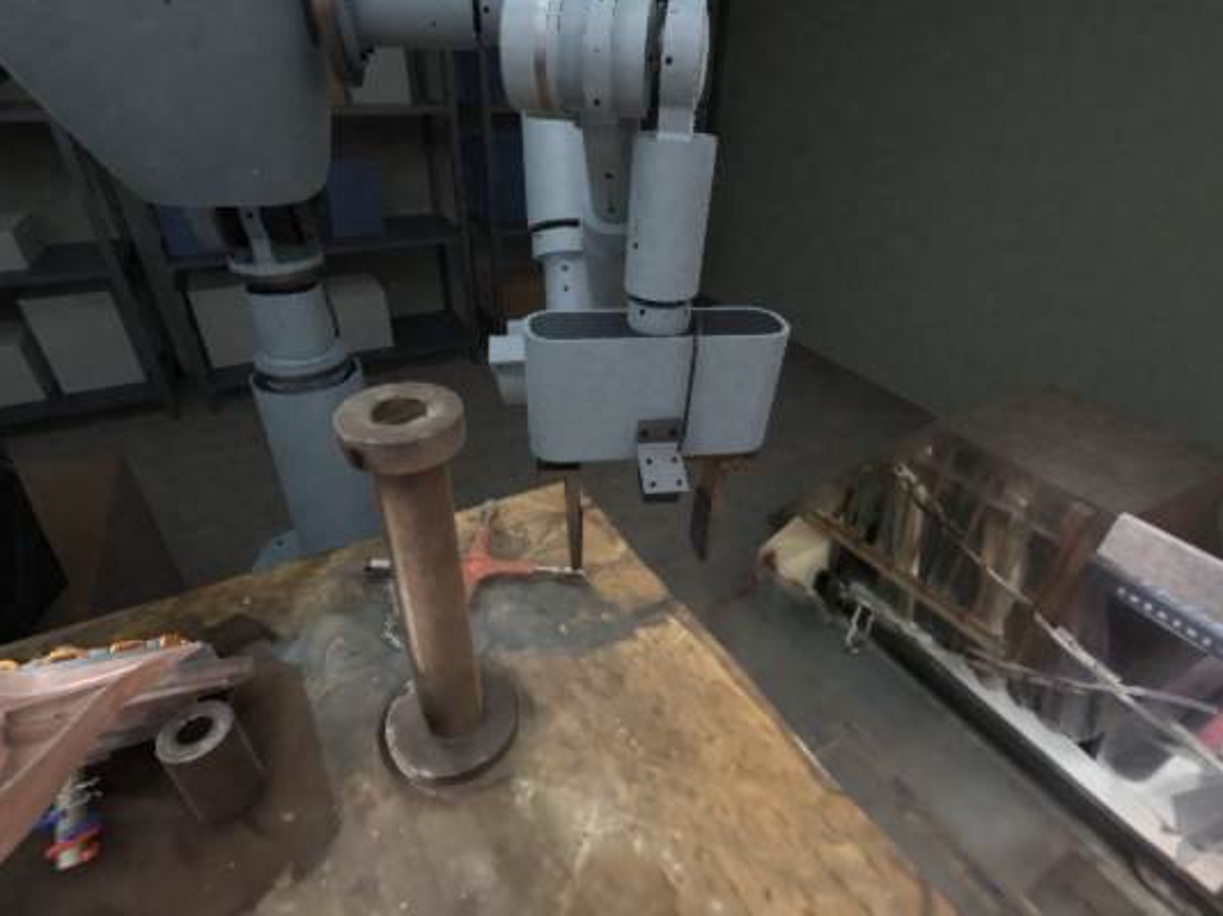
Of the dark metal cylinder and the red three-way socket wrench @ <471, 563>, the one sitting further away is the red three-way socket wrench.
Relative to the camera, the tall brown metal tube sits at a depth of 441 millimetres.
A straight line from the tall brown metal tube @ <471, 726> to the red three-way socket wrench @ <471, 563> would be 169 millimetres long.
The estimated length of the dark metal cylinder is 80 millimetres.
